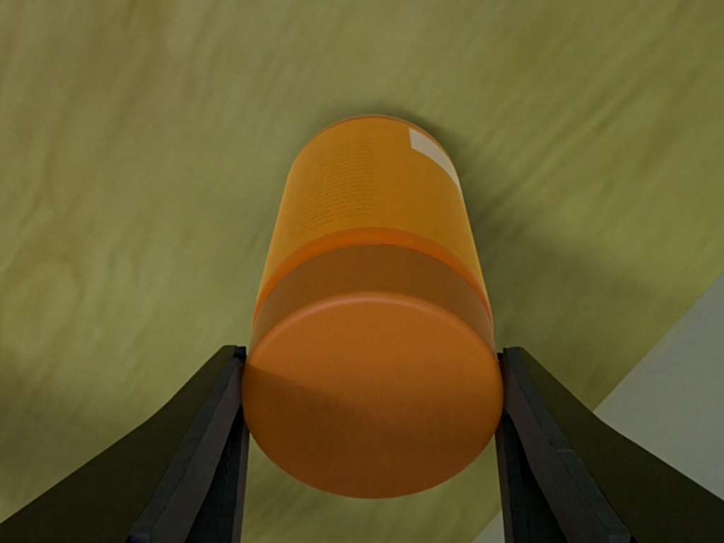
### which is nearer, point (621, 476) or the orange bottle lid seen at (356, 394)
point (621, 476)

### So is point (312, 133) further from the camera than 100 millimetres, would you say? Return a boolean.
true

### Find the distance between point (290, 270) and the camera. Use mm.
153 millimetres

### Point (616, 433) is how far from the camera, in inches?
4.5 inches

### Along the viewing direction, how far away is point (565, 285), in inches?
11.2 inches

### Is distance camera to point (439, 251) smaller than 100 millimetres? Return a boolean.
false

